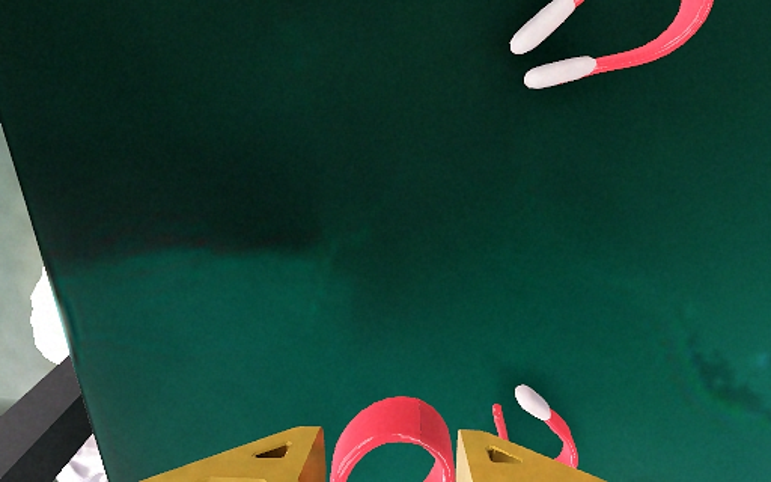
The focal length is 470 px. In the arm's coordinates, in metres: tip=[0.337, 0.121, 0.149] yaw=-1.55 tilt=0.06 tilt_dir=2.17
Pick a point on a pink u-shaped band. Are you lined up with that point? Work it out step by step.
Pink u-shaped band: at (681, 26)
Going straight down, the gripper lands at: (406, 292)
Offset right in the picture ≈ 0.058 m
Offset up in the picture ≈ 0.072 m
Picture right, in the arm's axes = (cos(yaw), sin(yaw)) = (cos(-1.55), sin(-1.55)) = (0.021, -1.000)
Picture up, in the arm's axes = (-sin(yaw), cos(yaw)) = (1.000, 0.021)
Move = offset right · picture right + offset up · picture up = 0.058 · (0.021, -1.000) + 0.072 · (1.000, 0.021) = (0.073, -0.056) m
Target = tip + move = (0.337, 0.121) + (0.073, -0.056) = (0.410, 0.065) m
Length of the move = √(0.073² + (-0.056)²) = 0.092 m
Lined up (within 0.02 m)? 0.092 ≥ 0.02, so no
